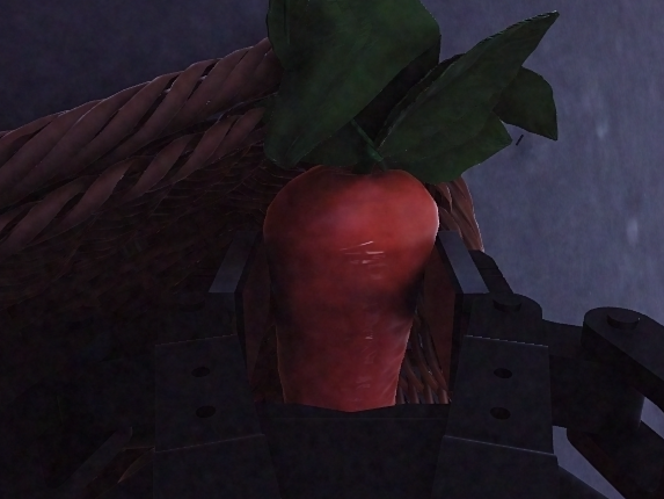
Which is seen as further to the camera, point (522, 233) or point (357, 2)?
point (522, 233)

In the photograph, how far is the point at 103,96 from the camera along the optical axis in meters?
0.170

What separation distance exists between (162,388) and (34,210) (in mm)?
34

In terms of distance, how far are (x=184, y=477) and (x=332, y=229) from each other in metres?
0.070

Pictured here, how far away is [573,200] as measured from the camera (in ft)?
1.099

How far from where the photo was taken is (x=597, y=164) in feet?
1.169

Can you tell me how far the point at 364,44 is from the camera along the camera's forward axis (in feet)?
0.407

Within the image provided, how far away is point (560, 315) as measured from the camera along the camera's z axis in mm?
318

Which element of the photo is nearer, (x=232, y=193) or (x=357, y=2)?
(x=357, y=2)

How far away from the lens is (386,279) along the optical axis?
0.438ft

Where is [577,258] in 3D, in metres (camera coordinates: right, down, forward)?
(0.127, 0.004, 0.333)

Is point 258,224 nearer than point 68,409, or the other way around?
point 68,409

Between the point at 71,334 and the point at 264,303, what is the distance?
5.5 centimetres

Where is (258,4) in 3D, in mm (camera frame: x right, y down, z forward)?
(-23, -79, 207)

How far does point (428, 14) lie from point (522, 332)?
66 mm

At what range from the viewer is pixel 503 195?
29.2 centimetres

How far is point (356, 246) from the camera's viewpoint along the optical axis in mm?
128
